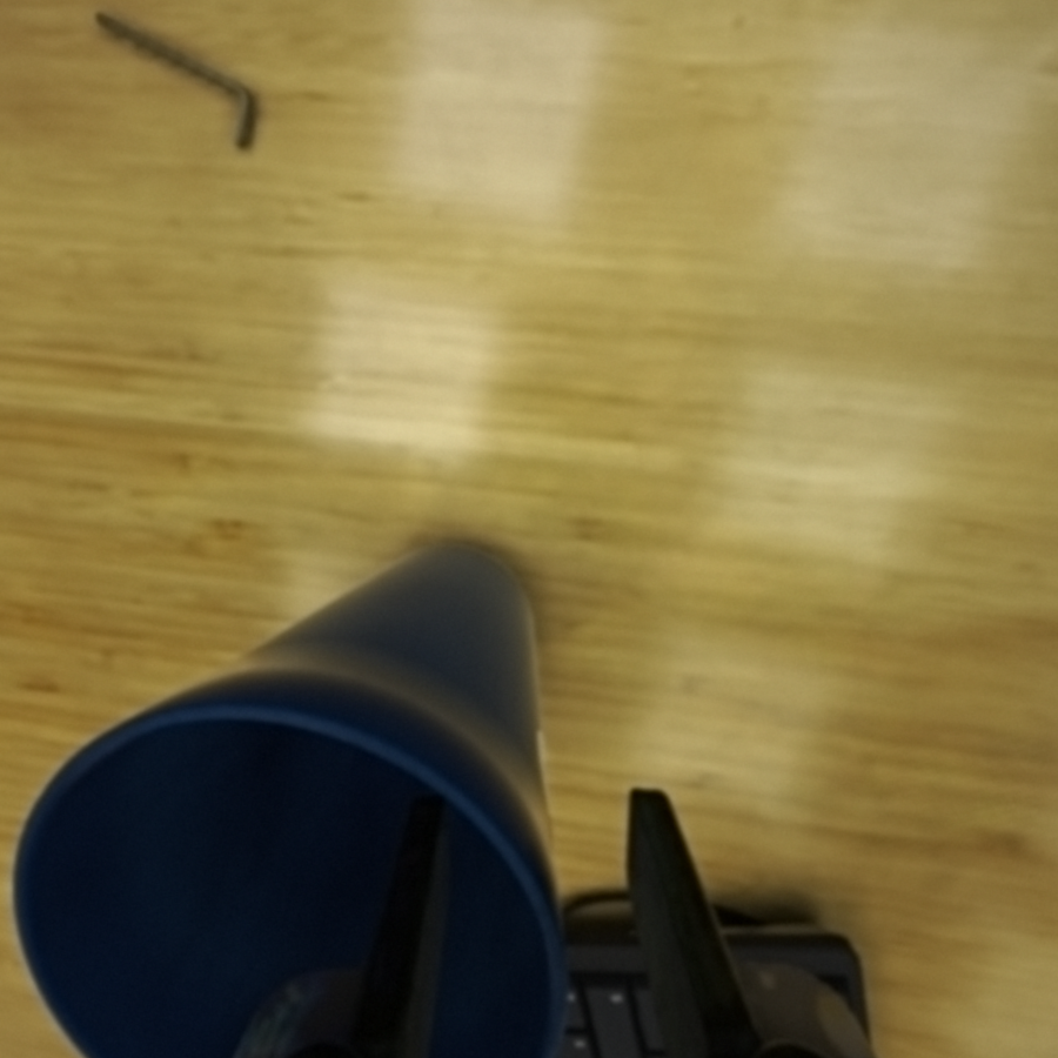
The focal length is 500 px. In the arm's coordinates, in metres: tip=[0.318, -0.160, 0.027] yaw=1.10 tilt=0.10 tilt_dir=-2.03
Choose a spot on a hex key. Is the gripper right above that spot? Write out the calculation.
Hex key: pixel (160, 52)
Spot straight below the gripper: (540, 792)
Error right in the picture: about -0.128 m
Error up in the picture: about 0.186 m
Picture right, in the arm's axes = (cos(yaw), sin(yaw)) = (cos(1.10), sin(1.10)) = (0.454, 0.891)
Picture up, in the arm's axes = (-sin(yaw), cos(yaw)) = (-0.891, 0.454)
Move = error right * picture right + error up * picture up = -0.128 * (0.454, 0.891) + 0.186 * (-0.891, 0.454) = (-0.224, -0.030) m
New position = tip + move = (0.318, -0.160) + (-0.224, -0.030) = (0.094, -0.190) m
Length of the move = sqrt((-0.224)^2 + (-0.030)^2) = 0.226 m
Lined up (within 0.02 m)? 0.226 >= 0.02, so no
